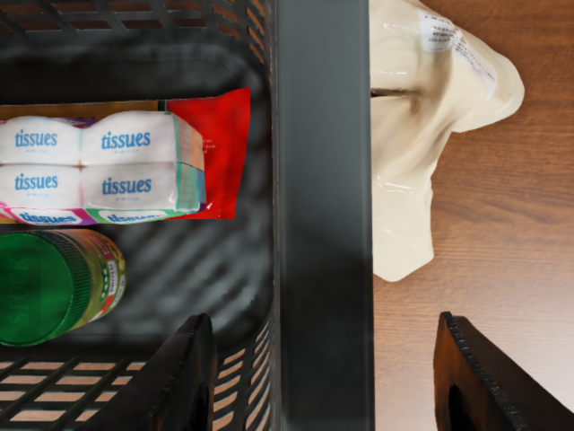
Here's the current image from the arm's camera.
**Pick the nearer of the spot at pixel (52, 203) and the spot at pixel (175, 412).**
The spot at pixel (175, 412).

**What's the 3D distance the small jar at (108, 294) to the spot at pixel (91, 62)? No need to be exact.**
About 17cm.

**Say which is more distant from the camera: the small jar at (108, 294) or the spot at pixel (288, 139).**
The small jar at (108, 294).

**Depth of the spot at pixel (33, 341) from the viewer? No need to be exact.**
About 28cm.

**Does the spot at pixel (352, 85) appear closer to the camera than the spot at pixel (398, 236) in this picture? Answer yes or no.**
Yes.

